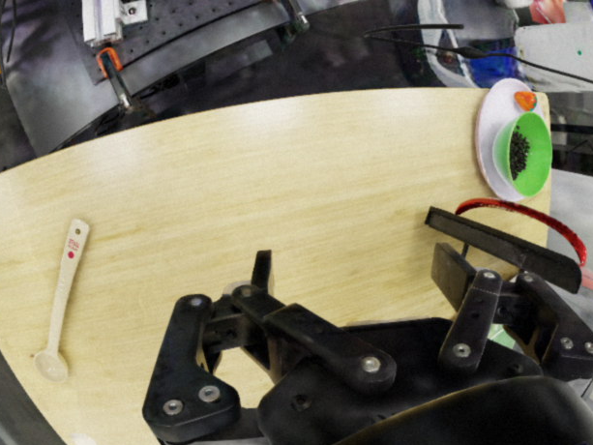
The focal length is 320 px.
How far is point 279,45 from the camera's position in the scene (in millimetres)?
505

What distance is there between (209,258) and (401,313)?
0.355 m

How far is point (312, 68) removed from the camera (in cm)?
118.4

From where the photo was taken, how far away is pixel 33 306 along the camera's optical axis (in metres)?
0.364

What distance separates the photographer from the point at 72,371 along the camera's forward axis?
0.403 meters

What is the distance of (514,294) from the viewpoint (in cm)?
10.9

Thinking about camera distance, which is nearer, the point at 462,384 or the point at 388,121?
the point at 462,384

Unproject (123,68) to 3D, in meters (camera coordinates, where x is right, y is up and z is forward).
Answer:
(-0.238, 0.213, 0.355)

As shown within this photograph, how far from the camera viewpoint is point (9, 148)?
0.910 metres

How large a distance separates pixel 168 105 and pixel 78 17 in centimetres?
69.0

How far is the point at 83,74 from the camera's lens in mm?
342

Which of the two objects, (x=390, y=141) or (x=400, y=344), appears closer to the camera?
(x=400, y=344)

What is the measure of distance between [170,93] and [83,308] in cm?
81.6

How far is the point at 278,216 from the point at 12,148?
128.7 cm

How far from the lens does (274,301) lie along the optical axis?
107mm

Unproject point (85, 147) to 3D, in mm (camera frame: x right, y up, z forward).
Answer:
(-277, 99, 344)

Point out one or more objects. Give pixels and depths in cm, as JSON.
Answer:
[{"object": "beige spoon", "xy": [48, 358], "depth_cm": 38.3}, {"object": "bright green bowl", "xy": [537, 172], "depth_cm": 49.9}, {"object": "toy strawberry", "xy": [524, 97], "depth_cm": 47.5}]

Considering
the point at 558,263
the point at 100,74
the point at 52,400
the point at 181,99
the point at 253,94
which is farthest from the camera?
the point at 253,94
